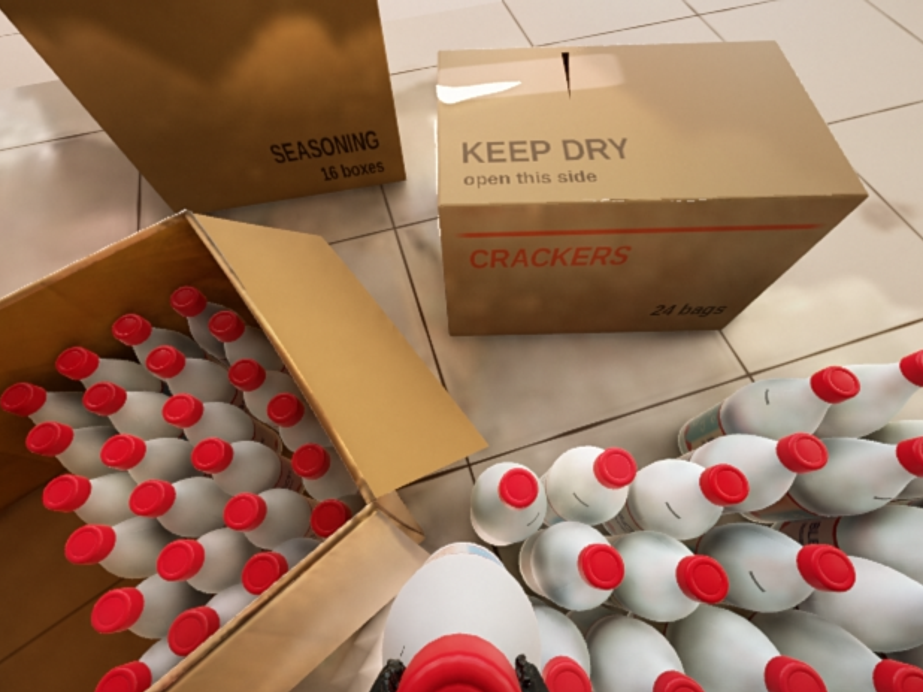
The true width of the closed brown carton seen at 532,242 is 390 millimeters.
The picture puts the closed brown carton seen at 532,242 at a depth of 424 millimeters.
